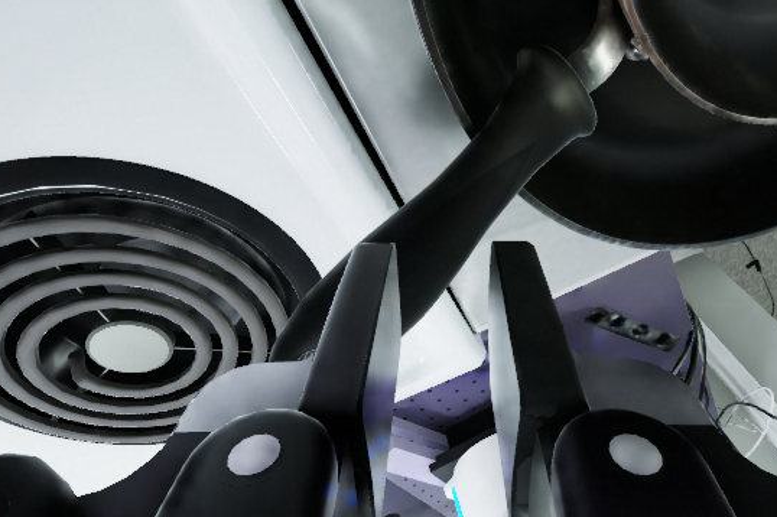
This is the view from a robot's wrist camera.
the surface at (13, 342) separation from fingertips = 28 cm
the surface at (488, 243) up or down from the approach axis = Down
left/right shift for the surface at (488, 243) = Right 2 cm
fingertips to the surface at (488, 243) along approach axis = 15 cm
